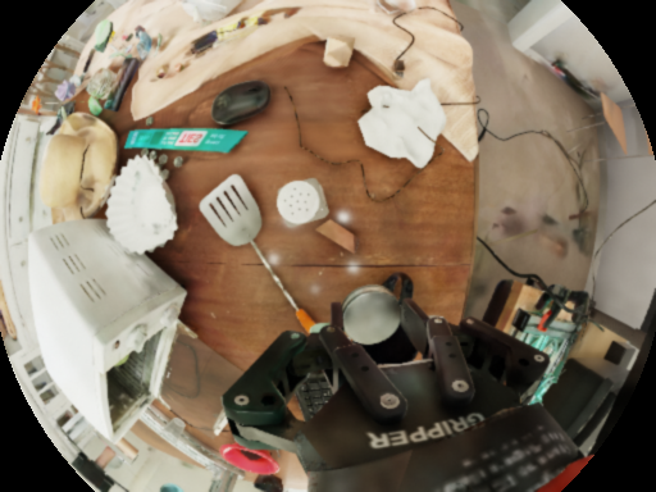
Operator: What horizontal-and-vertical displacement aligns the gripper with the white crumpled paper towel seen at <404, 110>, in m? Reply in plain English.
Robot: 0.072 meters to the right and 0.206 meters up, then it's aligned.
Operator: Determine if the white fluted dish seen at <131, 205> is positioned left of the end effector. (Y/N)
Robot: Y
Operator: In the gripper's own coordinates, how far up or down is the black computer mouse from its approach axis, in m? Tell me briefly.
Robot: Just 0.223 meters up.
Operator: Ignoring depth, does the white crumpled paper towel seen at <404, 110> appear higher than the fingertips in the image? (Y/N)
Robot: Y.
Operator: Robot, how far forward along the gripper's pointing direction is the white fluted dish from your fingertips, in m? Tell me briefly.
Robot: The white fluted dish: 0.161 meters.
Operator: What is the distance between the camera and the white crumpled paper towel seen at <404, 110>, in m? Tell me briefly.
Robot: Estimated at 0.263 meters.
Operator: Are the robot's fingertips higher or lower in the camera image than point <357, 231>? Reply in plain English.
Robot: The robot's fingertips are lower in the camera image.
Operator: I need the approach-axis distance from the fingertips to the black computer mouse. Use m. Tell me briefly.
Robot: 0.137 meters ahead.
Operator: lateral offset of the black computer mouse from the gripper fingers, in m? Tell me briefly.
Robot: That's 0.144 meters to the left.
